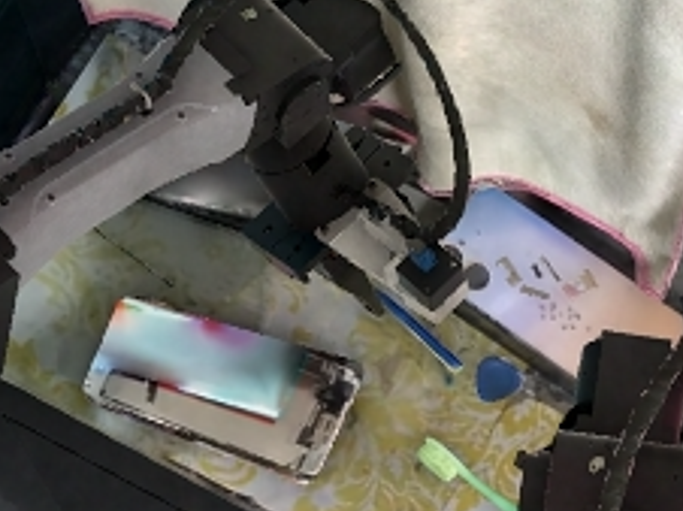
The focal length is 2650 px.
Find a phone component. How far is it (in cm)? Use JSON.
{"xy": [228, 379], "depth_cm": 166.3}
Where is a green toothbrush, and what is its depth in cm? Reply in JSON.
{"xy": [442, 455], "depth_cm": 165.4}
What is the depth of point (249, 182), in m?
1.721
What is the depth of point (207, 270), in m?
1.705
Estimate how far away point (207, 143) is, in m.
1.445
